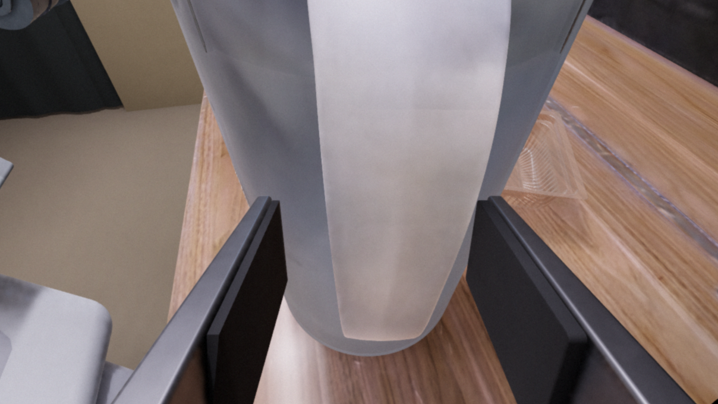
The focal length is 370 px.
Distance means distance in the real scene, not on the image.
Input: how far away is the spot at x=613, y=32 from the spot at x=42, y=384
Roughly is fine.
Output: approx. 101 cm
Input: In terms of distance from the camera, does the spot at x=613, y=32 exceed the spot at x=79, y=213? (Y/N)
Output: N
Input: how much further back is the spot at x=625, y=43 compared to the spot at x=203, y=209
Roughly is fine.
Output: approx. 28 cm
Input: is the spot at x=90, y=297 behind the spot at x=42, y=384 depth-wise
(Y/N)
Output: Y
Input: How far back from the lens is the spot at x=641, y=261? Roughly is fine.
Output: approx. 32 cm
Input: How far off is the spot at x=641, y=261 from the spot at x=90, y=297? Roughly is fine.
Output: approx. 152 cm
